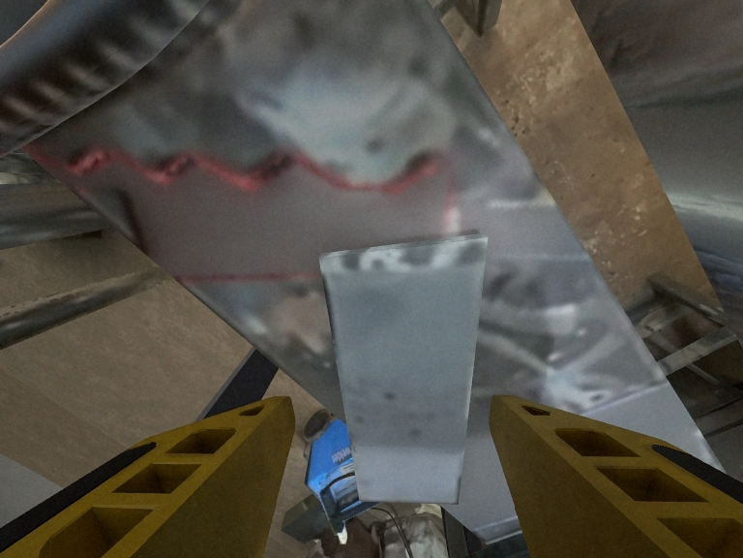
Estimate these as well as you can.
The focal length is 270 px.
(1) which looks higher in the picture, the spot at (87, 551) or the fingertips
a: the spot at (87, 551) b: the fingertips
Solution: b: the fingertips
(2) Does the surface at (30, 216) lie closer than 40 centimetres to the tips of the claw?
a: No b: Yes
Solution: b: Yes
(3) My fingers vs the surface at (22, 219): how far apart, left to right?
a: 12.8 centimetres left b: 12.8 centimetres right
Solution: a: 12.8 centimetres left
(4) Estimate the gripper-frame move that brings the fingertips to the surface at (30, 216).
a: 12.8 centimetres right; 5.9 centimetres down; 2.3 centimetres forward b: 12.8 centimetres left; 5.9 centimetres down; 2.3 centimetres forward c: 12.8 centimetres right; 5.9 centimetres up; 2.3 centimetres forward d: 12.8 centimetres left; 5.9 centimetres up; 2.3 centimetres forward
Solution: d: 12.8 centimetres left; 5.9 centimetres up; 2.3 centimetres forward
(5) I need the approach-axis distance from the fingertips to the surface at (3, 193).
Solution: 1.7 centimetres
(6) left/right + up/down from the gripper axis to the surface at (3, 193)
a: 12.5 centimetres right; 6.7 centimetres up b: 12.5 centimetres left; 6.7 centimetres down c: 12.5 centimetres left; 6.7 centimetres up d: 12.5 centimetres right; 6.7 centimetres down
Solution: c: 12.5 centimetres left; 6.7 centimetres up
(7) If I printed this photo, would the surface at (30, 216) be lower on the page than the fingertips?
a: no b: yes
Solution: a: no
